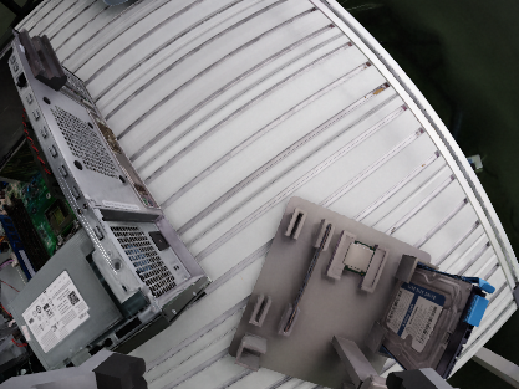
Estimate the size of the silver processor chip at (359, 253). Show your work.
Real size ≈ 3.7 cm
Endpoints: (352, 271), (364, 243)
Apparent size = sqrt((364 - 352)^2 + (271 - 243)^2) = 30 px
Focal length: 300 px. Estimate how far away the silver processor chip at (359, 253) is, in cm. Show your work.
Distance from the camera = focal length * real size / apparent size = 300 * 3.7 / 30 = 37.0 cm
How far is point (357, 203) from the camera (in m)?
0.364
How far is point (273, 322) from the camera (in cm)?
36.4
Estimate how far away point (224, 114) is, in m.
0.365
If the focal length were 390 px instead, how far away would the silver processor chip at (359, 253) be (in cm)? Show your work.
Distance from the camera = focal length * real size / apparent size = 390 * 3.7 / 30 = 48.1 cm
